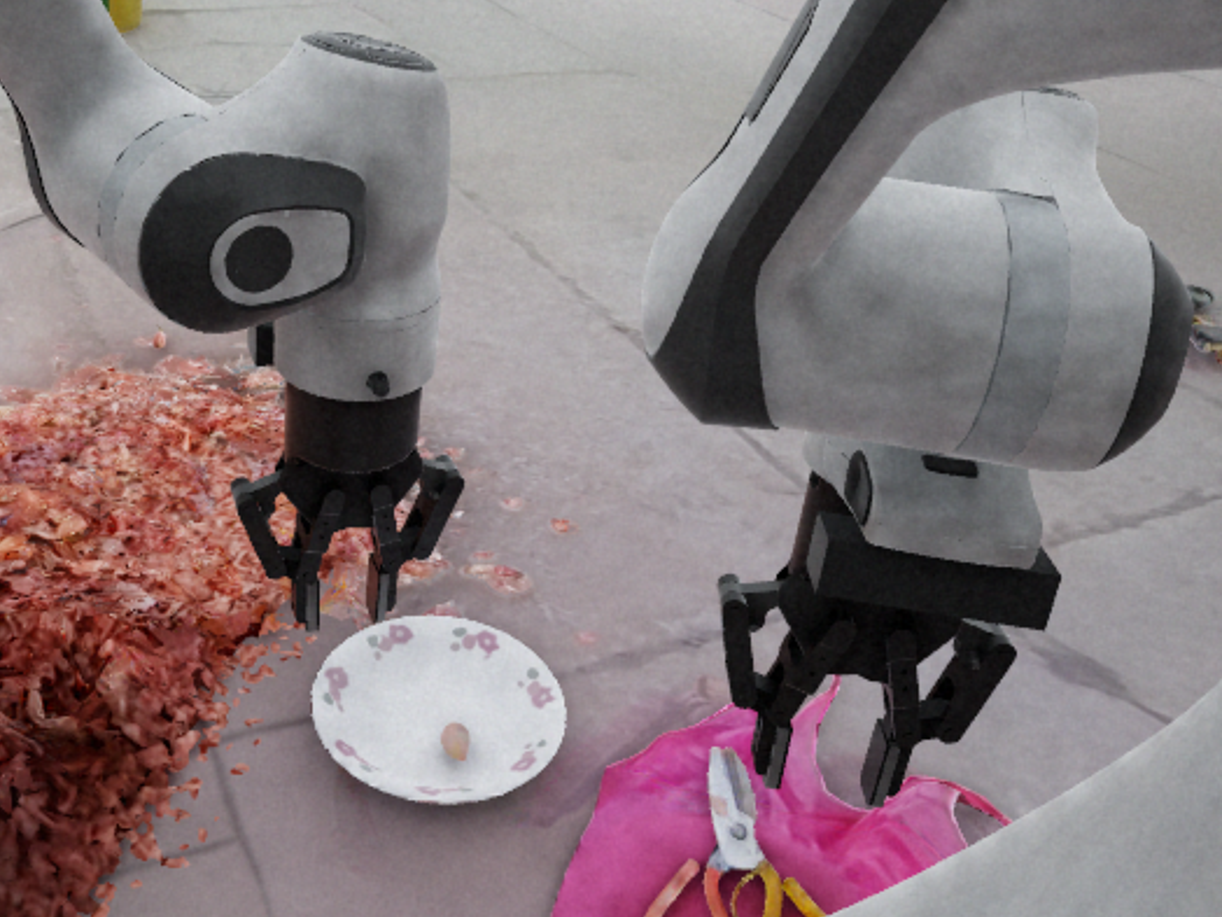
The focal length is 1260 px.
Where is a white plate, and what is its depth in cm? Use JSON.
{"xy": [395, 750], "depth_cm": 75.8}
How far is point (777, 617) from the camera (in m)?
0.900
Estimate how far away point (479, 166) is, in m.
1.690
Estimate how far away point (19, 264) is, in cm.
132.9
